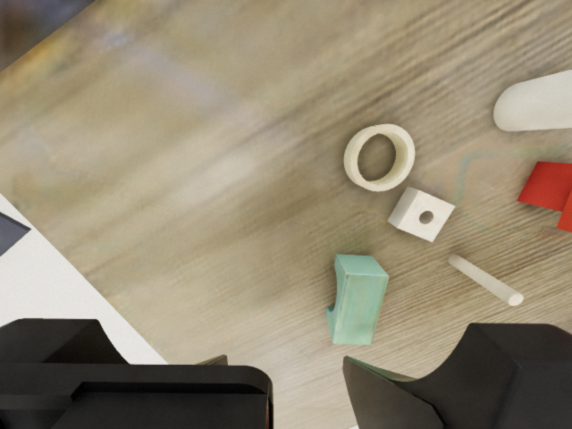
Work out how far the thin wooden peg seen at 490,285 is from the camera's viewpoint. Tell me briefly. About 14.1 centimeters from the camera.
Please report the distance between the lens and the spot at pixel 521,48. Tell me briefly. Maybe 13.3 centimeters.
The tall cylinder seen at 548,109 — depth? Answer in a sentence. It's about 11.4 centimeters away.
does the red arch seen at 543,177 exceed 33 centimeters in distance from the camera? No.
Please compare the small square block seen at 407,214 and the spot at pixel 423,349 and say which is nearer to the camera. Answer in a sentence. That's the small square block seen at 407,214.
